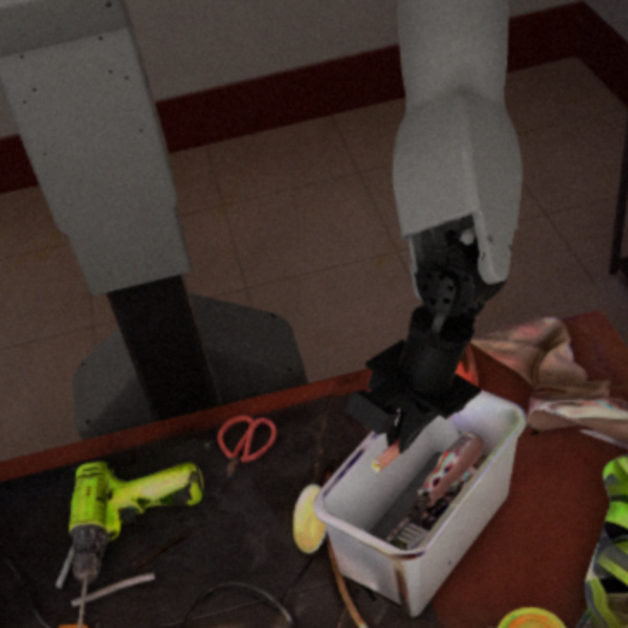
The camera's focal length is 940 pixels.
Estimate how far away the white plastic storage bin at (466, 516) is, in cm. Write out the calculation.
Real size: about 27.4 cm
Opposite edges: (347, 581), (488, 393)
Size in pixels = sqrt((488 - 347)^2 + (581 - 393)^2) = 235 px
Depth = focal length * real size / size in pixels = 940 * 27.4 / 235 = 109.6 cm
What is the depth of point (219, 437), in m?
1.302
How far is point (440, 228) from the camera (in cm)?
92.8
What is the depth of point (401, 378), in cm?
91.3
